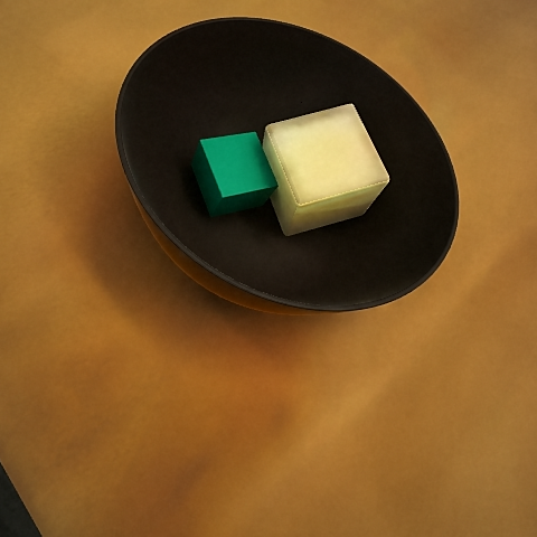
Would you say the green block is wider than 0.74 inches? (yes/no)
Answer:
Yes
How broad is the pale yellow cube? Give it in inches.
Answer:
~2 inches
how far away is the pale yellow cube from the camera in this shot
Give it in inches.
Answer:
~8 inches
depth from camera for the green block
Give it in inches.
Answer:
~8 inches
